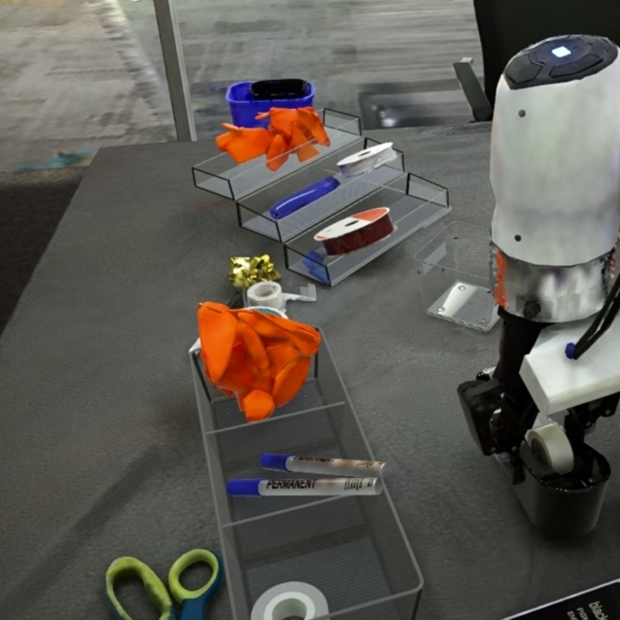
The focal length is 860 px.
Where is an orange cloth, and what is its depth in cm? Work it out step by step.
Pixel: (289, 122)
Edges: (220, 150), (320, 118)
Size in pixels = √((320 - 220)² + (150 - 118)²) = 105 px
True size ≈ 13.7 cm
Distance from the camera = focal length × true size / size in pixels = 860 × 13.7 / 105 = 112.2 cm
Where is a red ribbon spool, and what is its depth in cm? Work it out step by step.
Pixel: (334, 236)
Edges: (322, 246), (390, 219)
Size in pixels = √((390 - 322)² + (246 - 219)²) = 73 px
True size ≈ 9.0 cm
Distance from the camera = focal length × true size / size in pixels = 860 × 9.0 / 73 = 106.0 cm
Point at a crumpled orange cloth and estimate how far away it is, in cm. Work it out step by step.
Pixel: (255, 364)
Edges: (200, 351), (305, 380)
Size in pixels = √((305 - 200)² + (380 - 351)²) = 109 px
True size ≈ 10.8 cm
Distance from the camera = focal length × true size / size in pixels = 860 × 10.8 / 109 = 85.2 cm
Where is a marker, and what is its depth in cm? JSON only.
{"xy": [349, 484], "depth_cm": 67.3}
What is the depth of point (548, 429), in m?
0.69
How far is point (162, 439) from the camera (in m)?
0.81
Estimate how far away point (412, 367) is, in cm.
89.7
